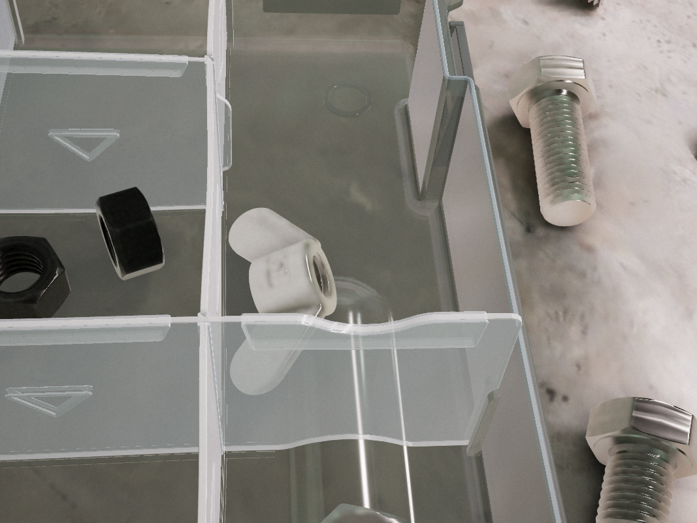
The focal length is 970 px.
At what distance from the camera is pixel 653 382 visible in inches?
9.82

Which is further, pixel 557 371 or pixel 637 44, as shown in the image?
pixel 637 44

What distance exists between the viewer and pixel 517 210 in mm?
282

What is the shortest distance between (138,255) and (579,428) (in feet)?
0.386

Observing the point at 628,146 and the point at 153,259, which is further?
the point at 628,146

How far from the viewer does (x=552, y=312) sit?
0.261 metres

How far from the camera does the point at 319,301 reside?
23.2cm

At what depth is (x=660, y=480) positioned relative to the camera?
0.214 meters

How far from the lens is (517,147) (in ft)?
0.975

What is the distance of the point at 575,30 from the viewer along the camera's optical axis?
0.333 m

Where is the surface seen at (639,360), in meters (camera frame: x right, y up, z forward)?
(0.076, -0.026, 0.253)

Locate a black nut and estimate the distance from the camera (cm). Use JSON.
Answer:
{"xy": [49, 286], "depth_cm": 23.7}

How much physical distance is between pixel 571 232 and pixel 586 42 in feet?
0.280

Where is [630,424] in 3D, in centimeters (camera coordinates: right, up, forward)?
(6.3, -3.6, 21.4)

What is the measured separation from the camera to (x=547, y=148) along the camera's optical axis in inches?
10.88

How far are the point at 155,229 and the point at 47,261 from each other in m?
0.028

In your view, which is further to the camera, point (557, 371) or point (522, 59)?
point (522, 59)

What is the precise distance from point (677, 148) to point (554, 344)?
0.088 meters

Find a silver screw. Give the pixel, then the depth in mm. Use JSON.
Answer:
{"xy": [556, 119], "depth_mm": 281}
